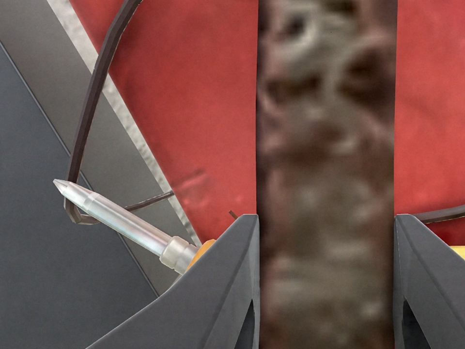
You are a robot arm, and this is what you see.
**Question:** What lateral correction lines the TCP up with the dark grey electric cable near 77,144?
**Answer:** 7.5 centimeters left

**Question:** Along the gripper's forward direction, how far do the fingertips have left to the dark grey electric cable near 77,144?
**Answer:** 7.9 centimeters

